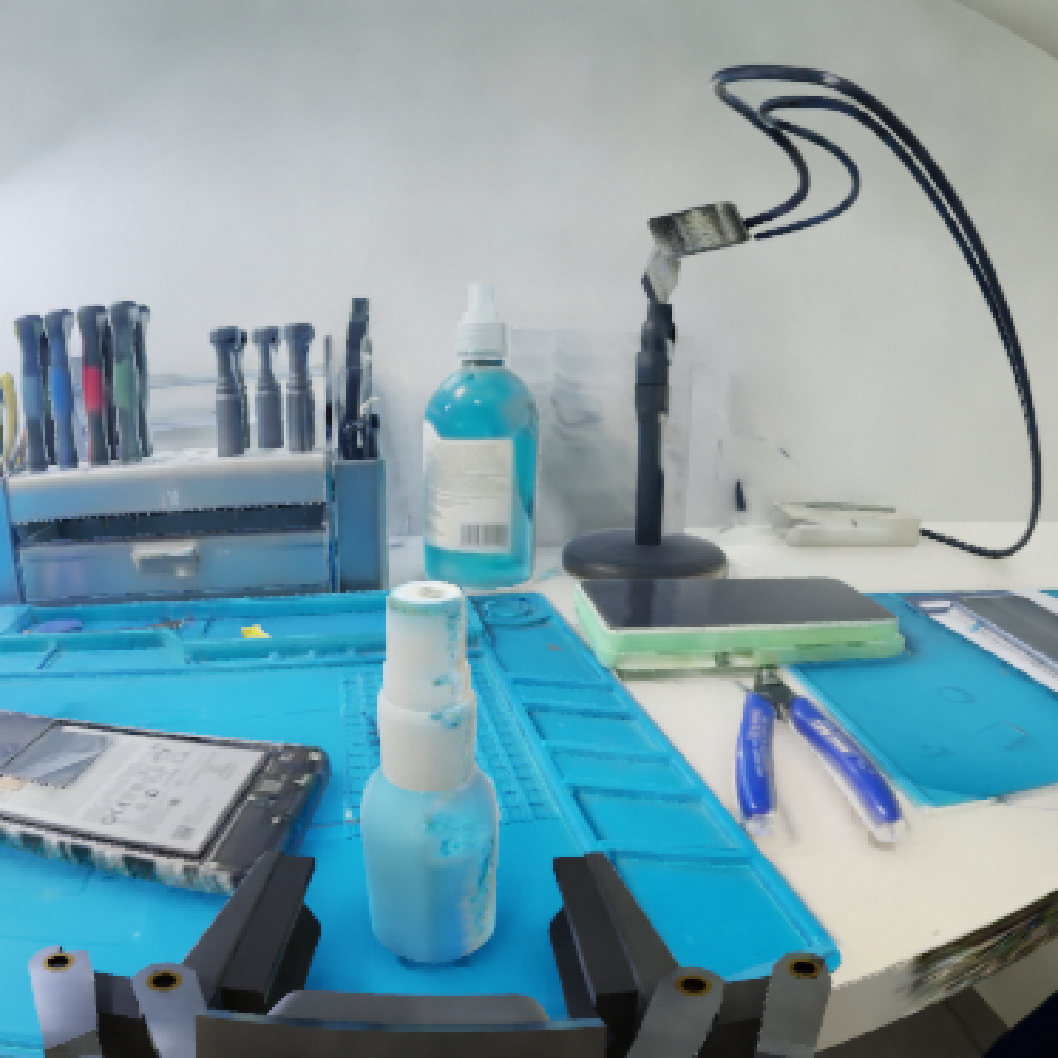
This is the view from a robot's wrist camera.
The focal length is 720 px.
Give the true size of the large blue liquid bottle @ [486, 475] along its longest axis. Give it in centimetres. Round it. Answer: 14cm
Find the true width of the large blue liquid bottle @ [486, 475]. Give it in centimetres. Round it. Answer: 7cm
what depth is the blue mat @ [911, 721] at
Give it in centimetres. Round it. Answer: 26cm
